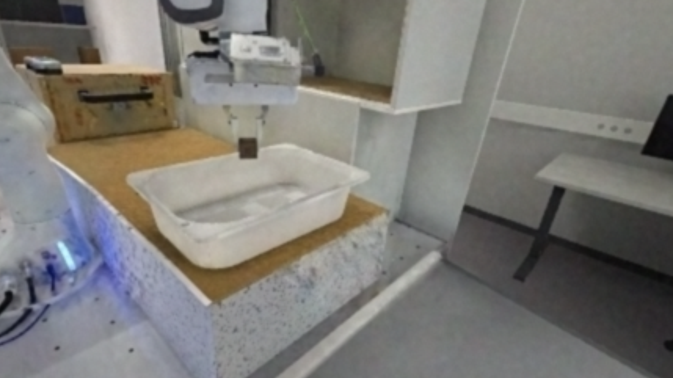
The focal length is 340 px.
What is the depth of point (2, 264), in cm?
72.9
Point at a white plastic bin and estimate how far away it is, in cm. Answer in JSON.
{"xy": [300, 187], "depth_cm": 87.7}
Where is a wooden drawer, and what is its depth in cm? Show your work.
Position in the image: (98, 115)
Edges: (108, 75), (115, 133)
Size in the image = sqrt((115 - 108)**2 + (133 - 75)**2) = 58 px
Real size ~ 19.5 cm
Distance = focal length * real size / size in the image = 340 * 19.5 / 58 = 114.3 cm
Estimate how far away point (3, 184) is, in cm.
69.3
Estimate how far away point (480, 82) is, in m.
0.948
